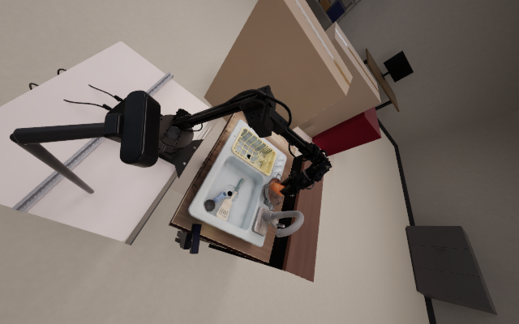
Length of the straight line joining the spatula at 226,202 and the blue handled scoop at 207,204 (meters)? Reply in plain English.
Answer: About 0.068 metres.
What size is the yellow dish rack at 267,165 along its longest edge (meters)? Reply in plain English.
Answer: close to 0.189 metres
